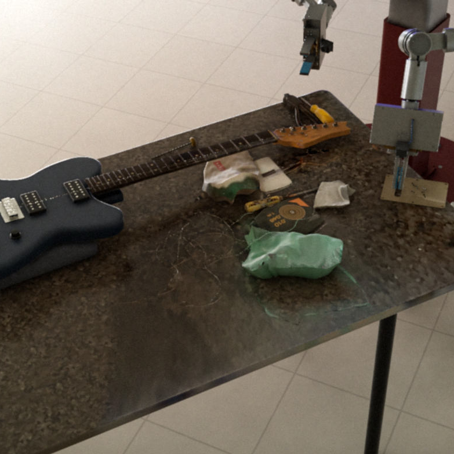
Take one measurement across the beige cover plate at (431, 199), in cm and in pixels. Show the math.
Physical size ≈ 13.8 cm
Opposite edges: (383, 186), (446, 196)
Size in the image = √((446 − 383)² + (196 − 186)²) = 64 px
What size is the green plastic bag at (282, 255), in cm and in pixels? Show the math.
Physical size ≈ 19.5 cm
Opposite edges: (249, 251), (340, 262)
Size in the image = √((340 − 249)² + (262 − 251)²) = 92 px
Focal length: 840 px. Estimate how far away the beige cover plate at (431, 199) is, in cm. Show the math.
Depth = focal length × physical size ÷ size in the image = 840 × 13.8 ÷ 64 = 181.1 cm
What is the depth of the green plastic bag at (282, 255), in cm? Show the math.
Depth = focal length × physical size ÷ size in the image = 840 × 19.5 ÷ 92 = 178.0 cm
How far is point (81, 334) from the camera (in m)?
1.612
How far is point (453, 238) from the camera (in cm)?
175.1
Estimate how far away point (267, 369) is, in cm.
248.2
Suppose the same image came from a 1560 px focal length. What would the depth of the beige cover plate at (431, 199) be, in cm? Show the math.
Depth = focal length × physical size ÷ size in the image = 1560 × 13.8 ÷ 64 = 336.4 cm
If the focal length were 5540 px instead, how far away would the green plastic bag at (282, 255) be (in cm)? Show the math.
Depth = focal length × physical size ÷ size in the image = 5540 × 19.5 ÷ 92 = 1174.2 cm
